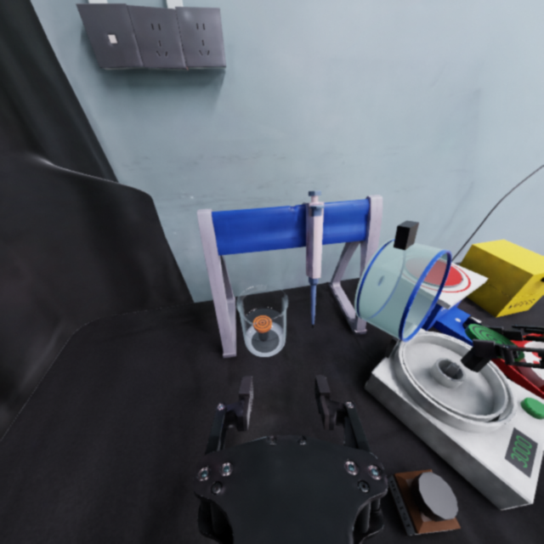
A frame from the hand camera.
Input: In the camera's picture, would you move the gripper up or down to point at the brown block at [416, 517]?
Output: down
Input: Sideways and up-down adjustment to point the claw at the lab equipment at [399, 307]?
Output: 14.8 cm right, 2.7 cm up
Input: How far do I shift left or right to line up with the grey disc at [440, 497]?
Output: 16.4 cm right
